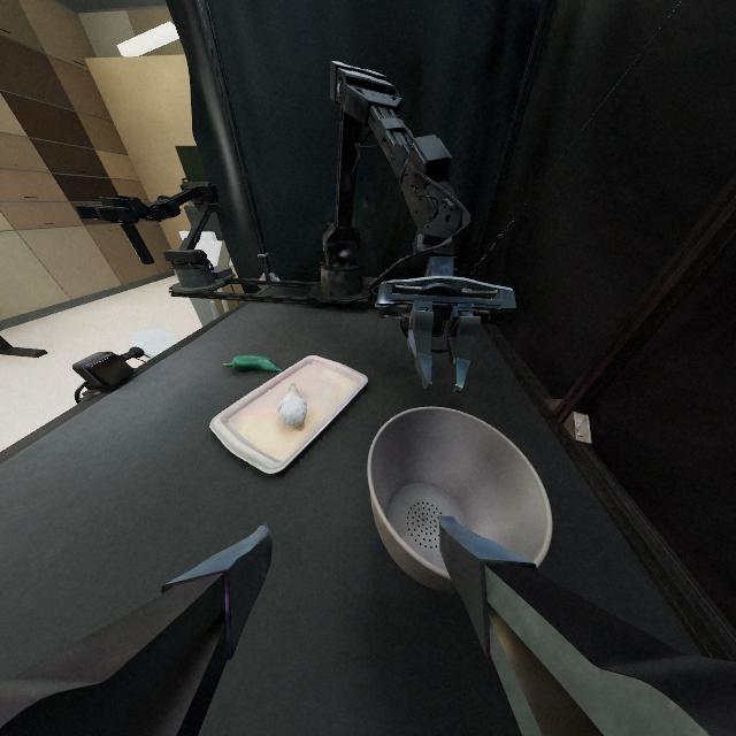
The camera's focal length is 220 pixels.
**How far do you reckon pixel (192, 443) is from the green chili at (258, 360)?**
Somewhere around 172 mm.

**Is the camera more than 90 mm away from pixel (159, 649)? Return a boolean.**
false

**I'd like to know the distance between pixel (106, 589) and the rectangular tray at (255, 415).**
197 mm

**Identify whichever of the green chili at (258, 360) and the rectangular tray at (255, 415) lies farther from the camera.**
Farther: the green chili

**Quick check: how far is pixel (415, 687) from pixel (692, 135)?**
About 555 mm, straight-line.

